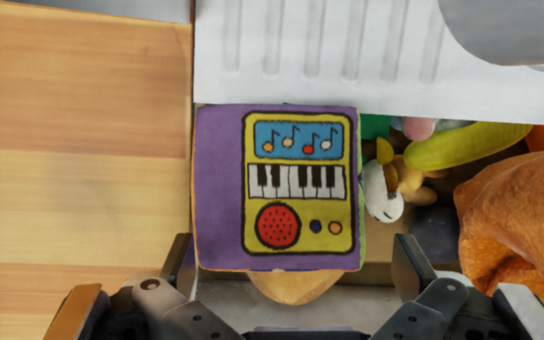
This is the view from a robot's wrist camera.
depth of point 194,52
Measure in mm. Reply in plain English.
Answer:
That's 211 millimetres.
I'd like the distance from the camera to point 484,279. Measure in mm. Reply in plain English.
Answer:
Roughly 302 millimetres.
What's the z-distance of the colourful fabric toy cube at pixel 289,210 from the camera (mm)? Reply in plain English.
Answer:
That's 205 millimetres.
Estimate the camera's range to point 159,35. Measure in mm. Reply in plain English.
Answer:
Around 202 millimetres.
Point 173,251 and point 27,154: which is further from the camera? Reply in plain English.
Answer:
Point 27,154 is the more distant one.
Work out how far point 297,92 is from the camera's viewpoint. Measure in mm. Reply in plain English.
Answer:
The camera is 214 millimetres from point 297,92.
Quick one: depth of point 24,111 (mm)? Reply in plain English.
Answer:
It's 209 millimetres away.
